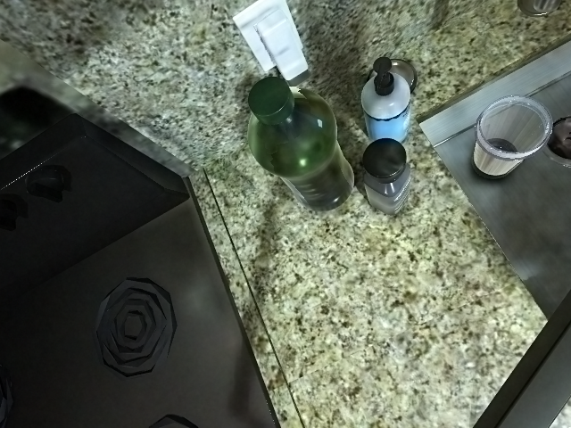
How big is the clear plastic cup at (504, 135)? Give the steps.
Actual size ≈ 14.5 cm
Edge pixels: (472, 158), (545, 106)
Size in the image = √((545 − 472)² + (158 − 106)²) = 90 px
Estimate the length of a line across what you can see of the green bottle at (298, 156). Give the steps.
Actual size ≈ 9.0 cm
Edge pixels: (273, 174), (337, 131)
Size in the image = √((337 − 273)² + (174 − 131)²) = 77 px
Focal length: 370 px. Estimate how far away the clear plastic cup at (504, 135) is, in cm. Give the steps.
Depth = focal length × actual size / size in the image = 370 × 14.5 / 90 = 59.6 cm
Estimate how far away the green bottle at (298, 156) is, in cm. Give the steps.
Depth = focal length × actual size / size in the image = 370 × 9.0 / 77 = 43.2 cm
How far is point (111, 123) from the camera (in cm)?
53.2
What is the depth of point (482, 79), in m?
0.599
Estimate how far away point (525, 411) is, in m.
0.144
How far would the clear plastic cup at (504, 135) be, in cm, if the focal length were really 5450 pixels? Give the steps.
Depth = focal length × actual size / size in the image = 5450 × 14.5 / 90 = 878.1 cm
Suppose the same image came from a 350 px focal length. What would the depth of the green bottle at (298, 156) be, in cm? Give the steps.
Depth = focal length × actual size / size in the image = 350 × 9.0 / 77 = 40.9 cm
